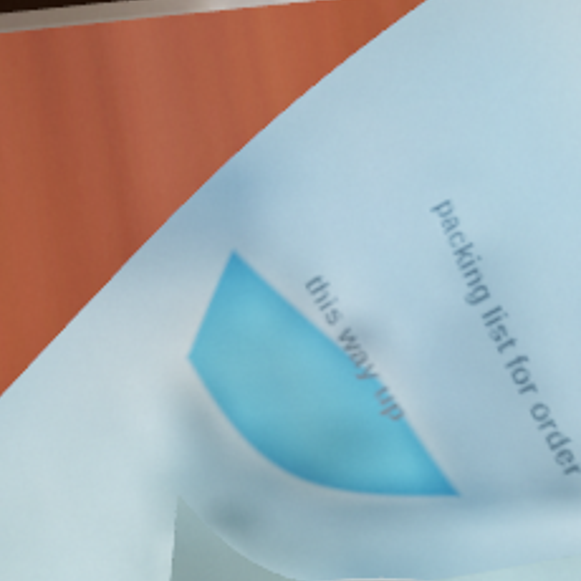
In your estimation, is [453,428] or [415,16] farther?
[415,16]

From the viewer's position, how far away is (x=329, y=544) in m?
0.864

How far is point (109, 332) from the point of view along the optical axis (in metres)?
0.906

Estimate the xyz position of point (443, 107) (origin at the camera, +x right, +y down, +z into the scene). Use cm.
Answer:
(2.7, -3.3, 94.6)

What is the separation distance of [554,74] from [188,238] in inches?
3.05

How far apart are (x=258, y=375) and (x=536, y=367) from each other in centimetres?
4.7

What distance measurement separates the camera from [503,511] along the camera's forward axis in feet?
2.846

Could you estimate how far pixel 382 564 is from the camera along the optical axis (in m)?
0.860

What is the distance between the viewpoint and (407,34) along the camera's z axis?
962 millimetres

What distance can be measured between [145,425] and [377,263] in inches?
2.18

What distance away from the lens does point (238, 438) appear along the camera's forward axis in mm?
884

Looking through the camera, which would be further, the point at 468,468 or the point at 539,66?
the point at 539,66

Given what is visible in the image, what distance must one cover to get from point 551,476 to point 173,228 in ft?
0.303

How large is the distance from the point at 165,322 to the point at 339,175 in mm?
48

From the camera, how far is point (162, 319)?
0.907 meters

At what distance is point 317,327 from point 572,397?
4.7 centimetres

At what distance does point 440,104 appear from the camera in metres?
0.947

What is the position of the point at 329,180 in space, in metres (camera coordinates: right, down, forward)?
(0.007, -0.019, 0.932)

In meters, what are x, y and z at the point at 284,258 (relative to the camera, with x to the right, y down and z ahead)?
(-0.001, -0.005, 0.917)

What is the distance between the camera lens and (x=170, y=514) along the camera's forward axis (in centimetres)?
87.1

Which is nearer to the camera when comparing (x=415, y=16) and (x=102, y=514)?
(x=102, y=514)
